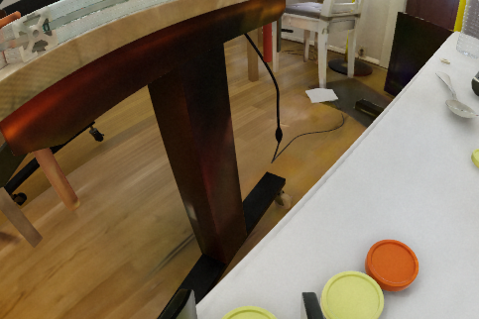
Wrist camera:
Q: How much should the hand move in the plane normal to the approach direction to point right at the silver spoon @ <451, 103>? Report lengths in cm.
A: Shift 24.0 cm right and 14.8 cm up.
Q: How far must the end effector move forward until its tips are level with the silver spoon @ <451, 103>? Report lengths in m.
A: That'd be 0.191 m.
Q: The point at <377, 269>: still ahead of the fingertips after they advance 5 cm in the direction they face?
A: No.
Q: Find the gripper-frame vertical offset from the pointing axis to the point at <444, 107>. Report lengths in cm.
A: Move the gripper 14.2 cm up.
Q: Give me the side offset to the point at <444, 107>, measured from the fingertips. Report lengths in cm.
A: 22.7 cm right or so.
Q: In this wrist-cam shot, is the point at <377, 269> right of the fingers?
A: Yes.
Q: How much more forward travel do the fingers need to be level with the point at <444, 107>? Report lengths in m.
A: About 0.190 m along the axis.
